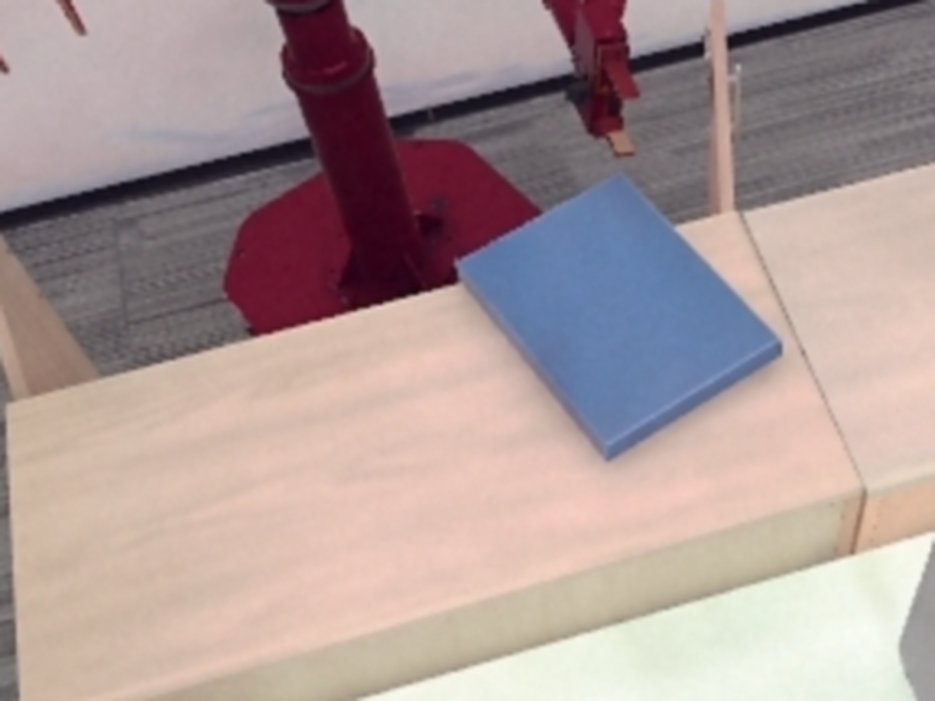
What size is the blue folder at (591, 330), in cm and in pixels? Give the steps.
Real span ≈ 24.5 cm
Edges: (536, 376), (694, 247)
Span in pixels = √((694 - 536)² + (376 - 247)²) = 204 px
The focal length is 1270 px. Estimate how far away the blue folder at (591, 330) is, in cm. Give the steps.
Depth = focal length × real span / span in pixels = 1270 × 24.5 / 204 = 152.5 cm
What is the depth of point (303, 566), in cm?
133.2
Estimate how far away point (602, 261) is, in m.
1.48
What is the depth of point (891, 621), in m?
1.43
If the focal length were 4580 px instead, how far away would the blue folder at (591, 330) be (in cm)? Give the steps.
Depth = focal length × real span / span in pixels = 4580 × 24.5 / 204 = 550.0 cm
